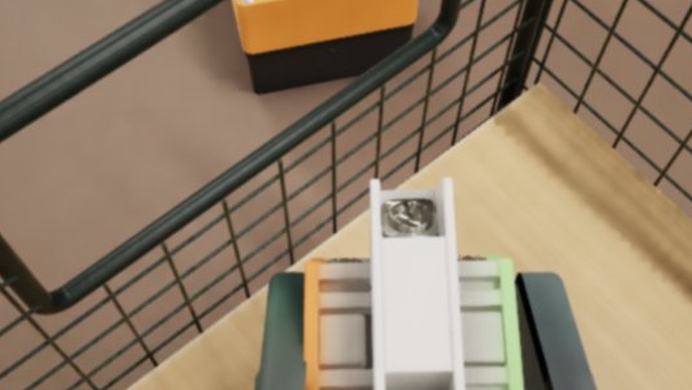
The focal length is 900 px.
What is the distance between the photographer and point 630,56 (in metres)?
0.42

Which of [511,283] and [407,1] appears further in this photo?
[407,1]

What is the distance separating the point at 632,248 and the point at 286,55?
0.22 metres

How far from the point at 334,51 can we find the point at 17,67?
0.488 feet

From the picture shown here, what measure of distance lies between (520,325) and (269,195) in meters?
0.26

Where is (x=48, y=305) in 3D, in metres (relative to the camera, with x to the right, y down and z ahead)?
(-0.048, 0.018, 0.147)

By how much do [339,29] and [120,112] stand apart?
108mm

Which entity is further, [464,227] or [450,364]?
[464,227]

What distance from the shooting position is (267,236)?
37.9cm

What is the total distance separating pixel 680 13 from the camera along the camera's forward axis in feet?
1.42

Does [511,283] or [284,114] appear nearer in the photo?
[511,283]

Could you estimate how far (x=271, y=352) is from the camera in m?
0.12

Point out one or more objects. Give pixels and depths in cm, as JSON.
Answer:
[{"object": "black wire shelf", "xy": [575, 206], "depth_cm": 20.5}]

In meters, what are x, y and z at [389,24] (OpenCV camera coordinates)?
(0.018, -0.073, 0.384)

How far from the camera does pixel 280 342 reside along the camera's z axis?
0.403 ft

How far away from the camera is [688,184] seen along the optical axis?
39.0cm

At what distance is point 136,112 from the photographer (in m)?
0.41

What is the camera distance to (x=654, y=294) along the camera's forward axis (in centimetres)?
19.5
